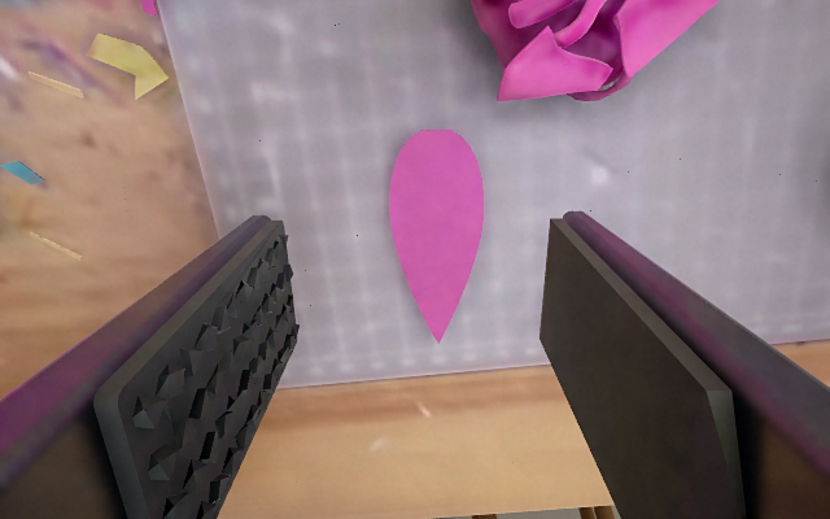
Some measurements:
if the hand moves 100 mm straight ahead, does it still fall short of the yellow paper scrap located at column 129, row 62
Write 1 for yes and 0 for no. 0
left/right + up/down from the tool axis to the pink petal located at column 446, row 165 That's 8 mm right and 13 mm up.
How far laterally do the gripper fingers have to travel to be aligned with the yellow paper scrap located at column 129, row 62? 74 mm left or so.
